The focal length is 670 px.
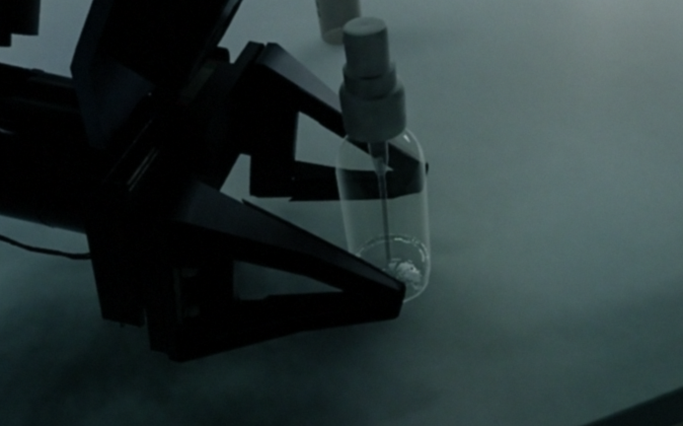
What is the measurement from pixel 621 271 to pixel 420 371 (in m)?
0.094

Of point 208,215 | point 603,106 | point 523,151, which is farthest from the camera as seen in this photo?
point 603,106

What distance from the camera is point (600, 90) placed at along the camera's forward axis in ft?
1.217

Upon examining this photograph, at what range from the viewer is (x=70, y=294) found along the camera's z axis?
0.299m

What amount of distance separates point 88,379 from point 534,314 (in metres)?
0.175

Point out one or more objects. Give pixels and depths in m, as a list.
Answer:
- clear pump bottle [362, 171]: 0.227 m

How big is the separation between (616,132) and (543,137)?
37 mm

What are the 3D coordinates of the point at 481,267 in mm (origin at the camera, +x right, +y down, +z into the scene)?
(59, 23, 278)

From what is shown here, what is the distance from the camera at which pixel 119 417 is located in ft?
0.801

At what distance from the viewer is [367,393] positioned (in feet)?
0.780

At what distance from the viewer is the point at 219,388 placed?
0.248m

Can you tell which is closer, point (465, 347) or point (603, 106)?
point (465, 347)

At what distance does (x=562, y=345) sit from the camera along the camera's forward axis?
24.2cm

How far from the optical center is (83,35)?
191mm

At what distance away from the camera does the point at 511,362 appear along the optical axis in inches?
9.44

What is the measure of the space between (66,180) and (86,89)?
0.043 metres

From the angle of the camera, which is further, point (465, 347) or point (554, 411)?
point (465, 347)

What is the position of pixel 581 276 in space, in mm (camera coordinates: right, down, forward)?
(98, 26, 267)
